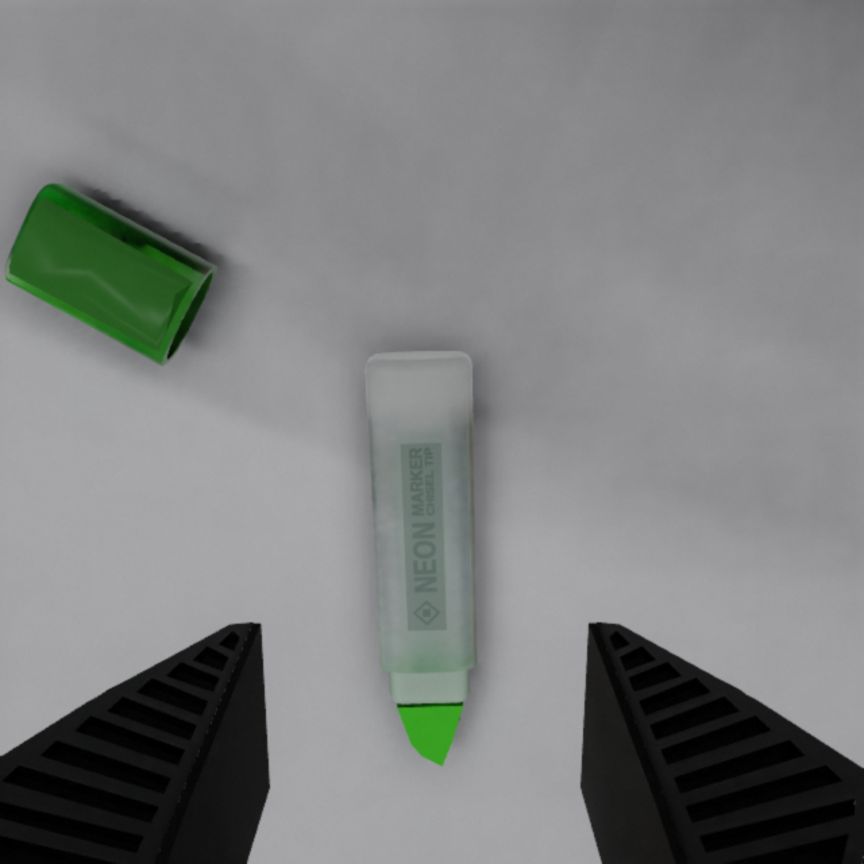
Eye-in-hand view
How broad is the highlighter pen near <413, 412>?
[A] 23 mm [B] 13 mm [C] 8 mm [D] 41 mm
[A]
